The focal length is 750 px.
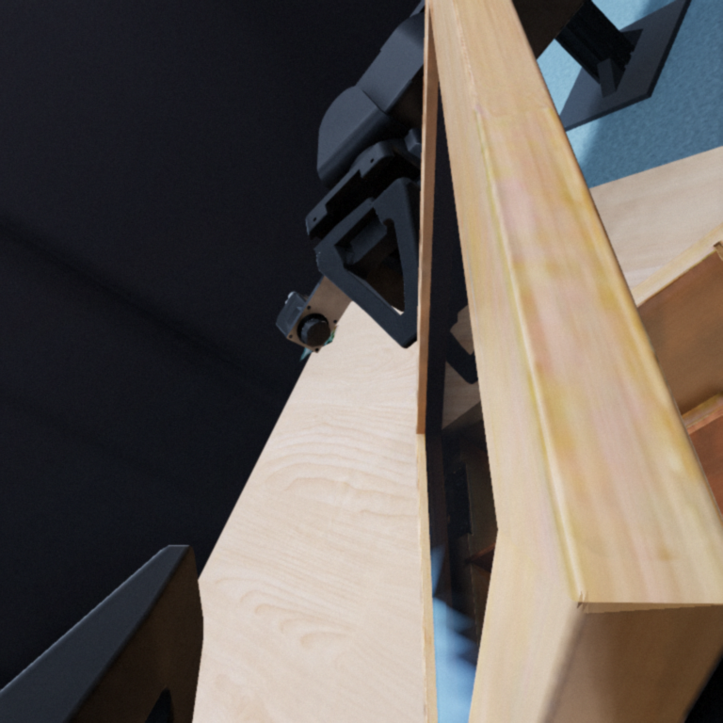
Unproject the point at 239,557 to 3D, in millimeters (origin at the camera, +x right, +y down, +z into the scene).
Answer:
(-106, 171, 655)

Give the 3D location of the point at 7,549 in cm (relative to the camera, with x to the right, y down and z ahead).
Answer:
(-63.3, 33.5, 134.5)

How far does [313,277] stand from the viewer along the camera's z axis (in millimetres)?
1584

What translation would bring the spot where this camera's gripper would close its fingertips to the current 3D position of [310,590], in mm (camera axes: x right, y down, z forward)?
(-40, 136, 446)

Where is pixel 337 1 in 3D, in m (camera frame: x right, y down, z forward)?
(-0.052, -0.775, 1.620)

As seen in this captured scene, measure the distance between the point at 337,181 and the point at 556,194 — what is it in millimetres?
379

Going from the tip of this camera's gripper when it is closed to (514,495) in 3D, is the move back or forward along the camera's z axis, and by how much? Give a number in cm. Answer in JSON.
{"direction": "back", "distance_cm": 2.1}

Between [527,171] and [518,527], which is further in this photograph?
[527,171]

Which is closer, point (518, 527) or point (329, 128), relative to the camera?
point (518, 527)

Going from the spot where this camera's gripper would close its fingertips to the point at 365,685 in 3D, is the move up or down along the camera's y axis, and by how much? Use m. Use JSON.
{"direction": "down", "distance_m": 0.160}

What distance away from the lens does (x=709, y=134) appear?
144.1cm

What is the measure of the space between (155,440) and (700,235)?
1233 millimetres

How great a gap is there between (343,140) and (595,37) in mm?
1549

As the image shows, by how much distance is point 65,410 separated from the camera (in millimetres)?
1389

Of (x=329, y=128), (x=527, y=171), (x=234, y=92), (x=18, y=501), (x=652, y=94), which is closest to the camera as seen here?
(x=527, y=171)

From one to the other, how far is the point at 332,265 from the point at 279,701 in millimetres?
296

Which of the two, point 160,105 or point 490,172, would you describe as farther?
point 160,105

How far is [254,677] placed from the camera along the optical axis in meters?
0.53

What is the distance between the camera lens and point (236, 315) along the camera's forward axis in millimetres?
1540

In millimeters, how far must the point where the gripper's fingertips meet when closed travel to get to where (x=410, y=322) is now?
262

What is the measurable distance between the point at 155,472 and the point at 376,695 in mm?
1132

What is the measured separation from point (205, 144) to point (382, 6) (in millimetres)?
546

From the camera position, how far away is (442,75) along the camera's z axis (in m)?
0.16

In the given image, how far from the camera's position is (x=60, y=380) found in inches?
54.47

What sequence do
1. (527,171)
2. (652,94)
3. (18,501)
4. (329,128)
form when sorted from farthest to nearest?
(652,94) > (18,501) > (329,128) > (527,171)

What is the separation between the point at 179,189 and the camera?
146.7cm

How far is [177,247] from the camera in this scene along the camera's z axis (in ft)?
4.86
